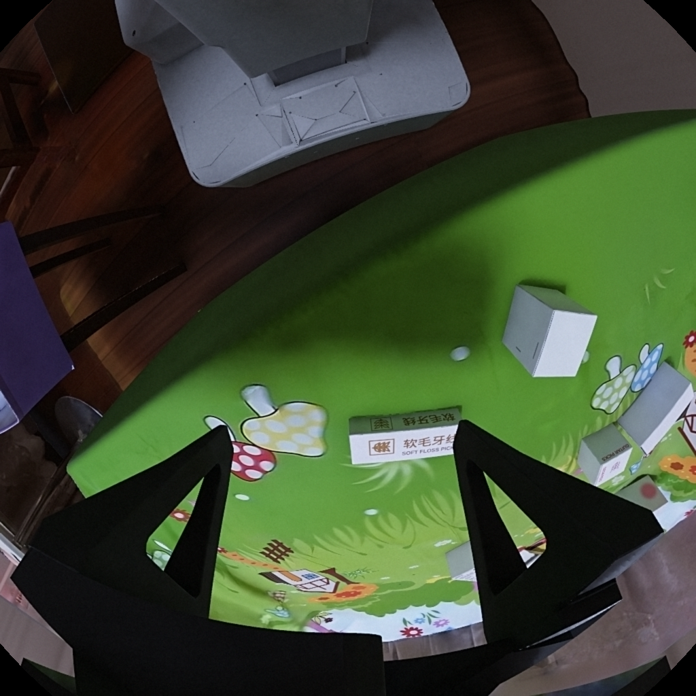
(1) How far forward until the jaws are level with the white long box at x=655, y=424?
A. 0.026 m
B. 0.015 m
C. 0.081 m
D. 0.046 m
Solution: D.
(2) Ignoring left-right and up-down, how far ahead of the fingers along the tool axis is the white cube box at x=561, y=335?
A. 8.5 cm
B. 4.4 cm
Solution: B.
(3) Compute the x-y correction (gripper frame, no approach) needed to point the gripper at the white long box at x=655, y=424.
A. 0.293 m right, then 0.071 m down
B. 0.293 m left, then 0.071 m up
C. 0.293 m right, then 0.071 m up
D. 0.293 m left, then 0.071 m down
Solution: A.
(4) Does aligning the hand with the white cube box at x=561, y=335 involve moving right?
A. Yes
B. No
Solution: A.
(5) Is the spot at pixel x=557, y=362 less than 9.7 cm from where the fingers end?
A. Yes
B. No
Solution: B.
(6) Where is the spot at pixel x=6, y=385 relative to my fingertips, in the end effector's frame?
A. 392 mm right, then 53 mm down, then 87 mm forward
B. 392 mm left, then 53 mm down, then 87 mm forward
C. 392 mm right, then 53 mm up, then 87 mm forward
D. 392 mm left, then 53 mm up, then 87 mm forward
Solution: B.
